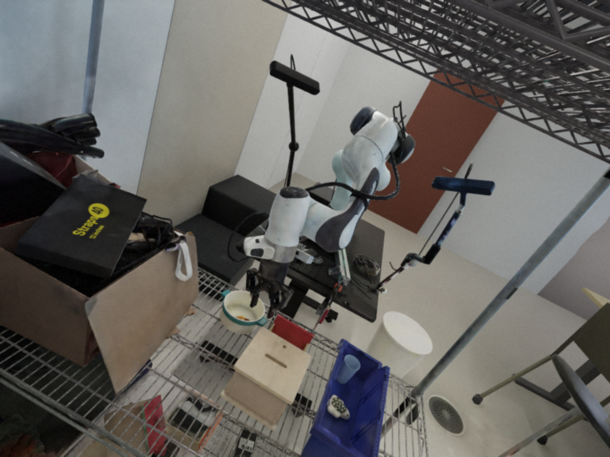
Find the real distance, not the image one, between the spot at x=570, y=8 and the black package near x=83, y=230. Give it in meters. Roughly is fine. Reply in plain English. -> About 0.78 meters apart.
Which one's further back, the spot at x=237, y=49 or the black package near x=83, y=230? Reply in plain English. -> I'd go with the spot at x=237, y=49.
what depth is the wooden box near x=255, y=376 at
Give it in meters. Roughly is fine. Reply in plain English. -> 0.69 meters.
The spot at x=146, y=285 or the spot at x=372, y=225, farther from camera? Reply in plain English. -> That would be the spot at x=372, y=225.
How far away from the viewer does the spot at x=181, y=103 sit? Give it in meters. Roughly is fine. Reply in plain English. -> It's about 1.56 meters away.
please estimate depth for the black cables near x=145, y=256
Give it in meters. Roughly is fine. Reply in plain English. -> About 0.74 meters from the camera.
